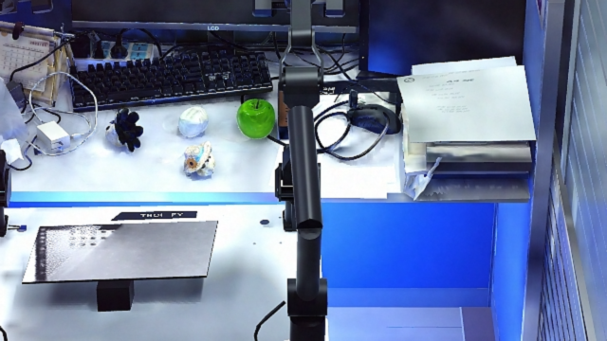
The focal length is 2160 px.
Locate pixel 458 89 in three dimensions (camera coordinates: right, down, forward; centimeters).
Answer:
(32.1, -16.8, 447.2)

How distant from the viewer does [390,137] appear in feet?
14.870

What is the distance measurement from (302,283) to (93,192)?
0.901 meters

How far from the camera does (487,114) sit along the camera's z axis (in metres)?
4.395

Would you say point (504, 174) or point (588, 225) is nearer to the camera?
point (588, 225)

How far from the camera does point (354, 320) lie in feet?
17.137

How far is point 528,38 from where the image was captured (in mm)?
4478

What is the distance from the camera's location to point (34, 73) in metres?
4.627

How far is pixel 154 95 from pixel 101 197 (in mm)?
345

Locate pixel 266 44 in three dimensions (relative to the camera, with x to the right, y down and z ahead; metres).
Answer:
(-0.084, -0.283, 4.862)

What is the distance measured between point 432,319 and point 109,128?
1.125m

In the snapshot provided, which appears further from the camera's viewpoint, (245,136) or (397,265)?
(397,265)

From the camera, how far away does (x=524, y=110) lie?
4404mm

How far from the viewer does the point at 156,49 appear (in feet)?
15.880

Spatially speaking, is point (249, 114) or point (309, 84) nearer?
point (309, 84)

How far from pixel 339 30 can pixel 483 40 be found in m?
0.310

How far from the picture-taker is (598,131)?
3.836 metres
